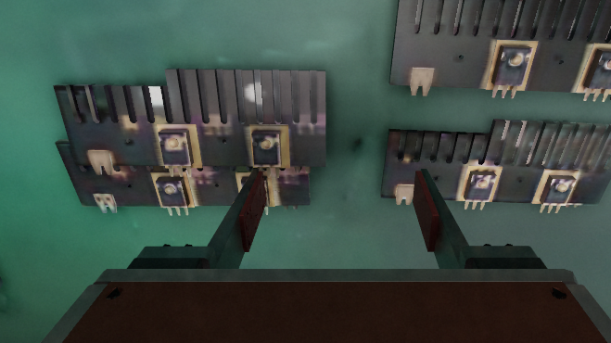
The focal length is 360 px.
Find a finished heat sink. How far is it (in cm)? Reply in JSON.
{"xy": [283, 118], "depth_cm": 21.0}
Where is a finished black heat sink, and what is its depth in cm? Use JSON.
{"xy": [532, 31], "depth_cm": 19.5}
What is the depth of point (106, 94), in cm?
20.3
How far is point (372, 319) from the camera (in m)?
0.098
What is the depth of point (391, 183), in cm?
23.7
